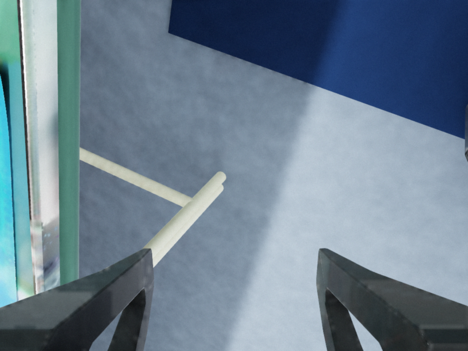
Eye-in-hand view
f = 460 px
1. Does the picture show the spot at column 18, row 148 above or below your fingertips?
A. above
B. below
A
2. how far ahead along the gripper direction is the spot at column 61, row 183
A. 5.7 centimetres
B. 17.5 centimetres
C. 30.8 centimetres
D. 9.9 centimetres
B
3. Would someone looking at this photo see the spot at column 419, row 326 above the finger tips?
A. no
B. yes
A
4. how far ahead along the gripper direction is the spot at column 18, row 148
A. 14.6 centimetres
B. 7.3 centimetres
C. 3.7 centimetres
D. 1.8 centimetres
A
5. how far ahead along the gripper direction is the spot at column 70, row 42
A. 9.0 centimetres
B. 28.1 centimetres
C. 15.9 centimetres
C
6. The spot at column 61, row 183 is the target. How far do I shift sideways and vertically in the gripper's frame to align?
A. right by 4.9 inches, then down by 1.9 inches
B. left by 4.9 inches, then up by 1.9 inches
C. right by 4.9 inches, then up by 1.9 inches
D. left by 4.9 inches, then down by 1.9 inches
D
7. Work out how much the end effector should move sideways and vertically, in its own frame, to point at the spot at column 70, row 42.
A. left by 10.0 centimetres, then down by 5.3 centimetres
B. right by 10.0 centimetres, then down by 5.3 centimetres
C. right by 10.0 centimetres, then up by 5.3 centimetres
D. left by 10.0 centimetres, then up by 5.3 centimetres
D
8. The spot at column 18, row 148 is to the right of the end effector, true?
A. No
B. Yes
A
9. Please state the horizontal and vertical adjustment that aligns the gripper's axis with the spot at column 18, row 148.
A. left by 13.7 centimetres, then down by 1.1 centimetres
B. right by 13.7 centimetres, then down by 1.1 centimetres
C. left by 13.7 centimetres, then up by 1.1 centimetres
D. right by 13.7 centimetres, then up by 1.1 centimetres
A
